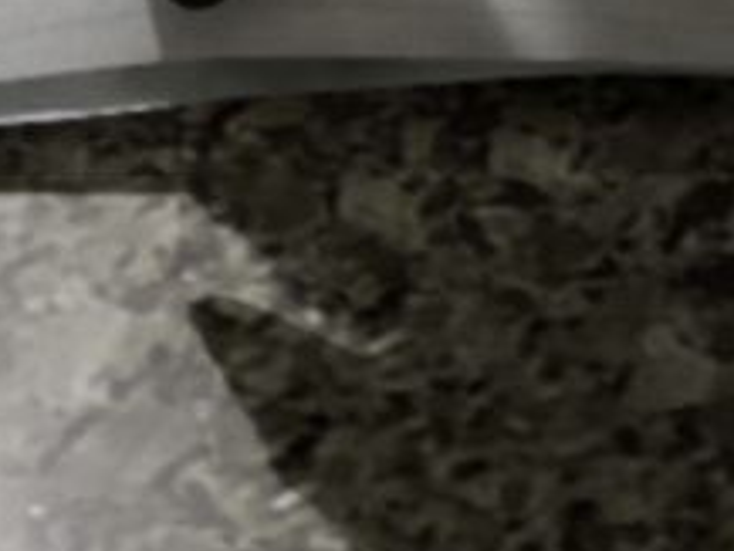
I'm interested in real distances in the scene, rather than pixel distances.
1. Judging from the image, how far is pixel (610, 55) from pixel (147, 38)?
0.070 meters
2. Tell me how far into the scene pixel (86, 69) sits, measured from the camera.
0.496 meters
3. Camera-to-pixel (498, 8) range?
0.507 meters
4. Distance of pixel (130, 21) from the lens?
0.497 meters
5. Checking: how far is pixel (147, 38) from my camera right now?
0.498 meters
6. Estimate depth: pixel (461, 55).
0.506 meters
7. Tell me the distance from the camera to pixel (610, 55).
0.510 meters
